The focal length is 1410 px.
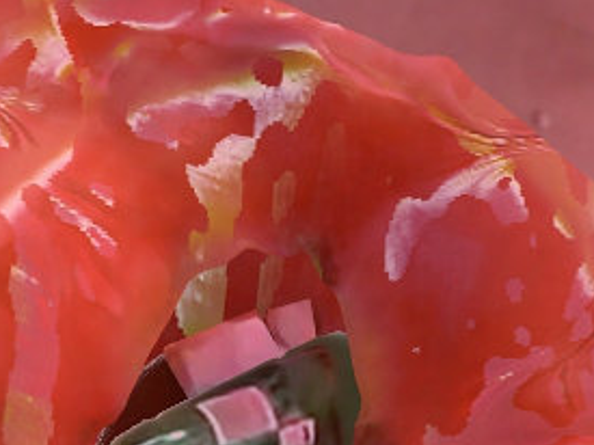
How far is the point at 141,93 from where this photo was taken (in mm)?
543

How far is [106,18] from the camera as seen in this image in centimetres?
55.1

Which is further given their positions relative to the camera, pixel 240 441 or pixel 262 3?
pixel 240 441

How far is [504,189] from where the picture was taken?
558 mm

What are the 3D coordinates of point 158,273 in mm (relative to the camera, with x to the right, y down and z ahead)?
(-52, 19, 556)

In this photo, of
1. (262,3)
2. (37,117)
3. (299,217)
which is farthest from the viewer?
(299,217)

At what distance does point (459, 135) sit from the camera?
56.3 centimetres

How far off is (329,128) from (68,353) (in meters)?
0.130

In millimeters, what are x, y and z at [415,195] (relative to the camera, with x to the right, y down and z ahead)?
(48, -11, 569)

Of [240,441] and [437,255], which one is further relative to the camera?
[240,441]

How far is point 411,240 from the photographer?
57.3 cm

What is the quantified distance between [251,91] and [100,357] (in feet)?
0.375

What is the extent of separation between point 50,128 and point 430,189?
5.84 inches

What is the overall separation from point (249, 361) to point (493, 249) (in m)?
0.184

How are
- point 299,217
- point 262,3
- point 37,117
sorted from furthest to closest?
point 299,217
point 262,3
point 37,117

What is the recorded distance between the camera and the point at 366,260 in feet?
1.984

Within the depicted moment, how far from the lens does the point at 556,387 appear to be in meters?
0.523

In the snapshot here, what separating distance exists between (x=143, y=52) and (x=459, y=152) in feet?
0.422

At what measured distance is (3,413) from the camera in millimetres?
504

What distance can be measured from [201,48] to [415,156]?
9.4cm

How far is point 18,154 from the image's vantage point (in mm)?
510

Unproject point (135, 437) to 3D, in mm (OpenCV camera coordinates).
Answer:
(-70, 94, 647)

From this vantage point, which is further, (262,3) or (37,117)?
(262,3)
